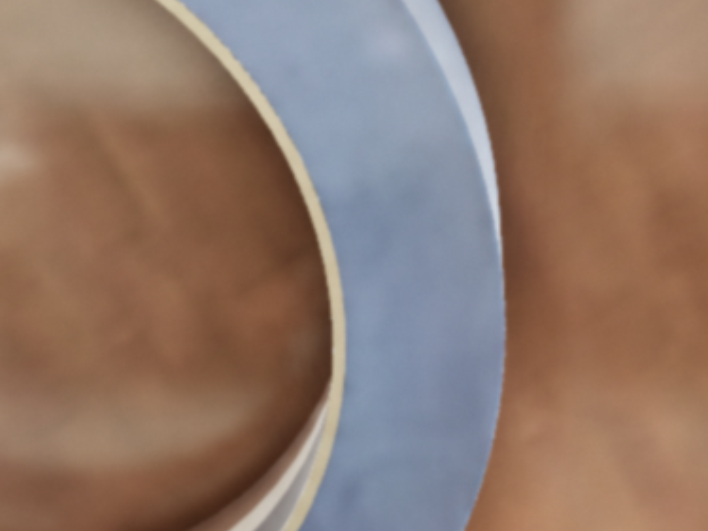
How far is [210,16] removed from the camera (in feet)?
0.40

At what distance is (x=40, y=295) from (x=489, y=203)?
59mm

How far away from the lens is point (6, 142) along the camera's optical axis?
157 mm

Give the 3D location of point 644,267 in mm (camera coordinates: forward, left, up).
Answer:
(156, -31, 0)

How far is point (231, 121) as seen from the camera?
0.506ft

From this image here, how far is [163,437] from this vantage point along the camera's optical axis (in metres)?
0.17

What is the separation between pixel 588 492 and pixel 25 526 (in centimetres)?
6.5

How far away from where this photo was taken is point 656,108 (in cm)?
15.0

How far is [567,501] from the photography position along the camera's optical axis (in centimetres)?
16.5

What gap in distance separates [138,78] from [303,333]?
0.03 m

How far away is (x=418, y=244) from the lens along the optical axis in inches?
5.02

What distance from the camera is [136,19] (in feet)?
0.50

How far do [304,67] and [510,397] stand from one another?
0.05m

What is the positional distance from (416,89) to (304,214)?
36 millimetres

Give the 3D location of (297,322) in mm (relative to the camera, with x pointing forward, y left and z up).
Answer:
(161, 6, -6)

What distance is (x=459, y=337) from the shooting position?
0.13 m

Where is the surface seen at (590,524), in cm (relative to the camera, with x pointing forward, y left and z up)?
(16.6, -2.7, -3.0)
